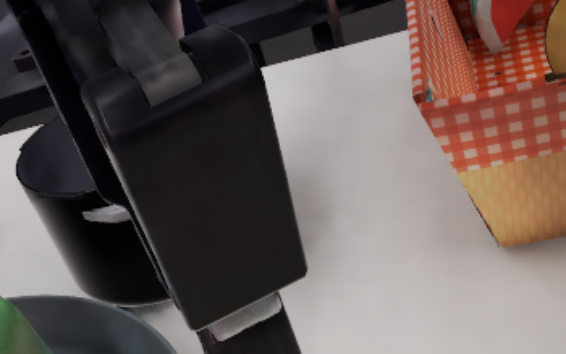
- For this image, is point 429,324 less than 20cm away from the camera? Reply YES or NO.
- NO
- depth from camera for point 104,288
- around 45.7cm
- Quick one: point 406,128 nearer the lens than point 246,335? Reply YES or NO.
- NO
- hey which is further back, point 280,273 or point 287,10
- point 287,10
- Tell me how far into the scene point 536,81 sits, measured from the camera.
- around 36.0cm
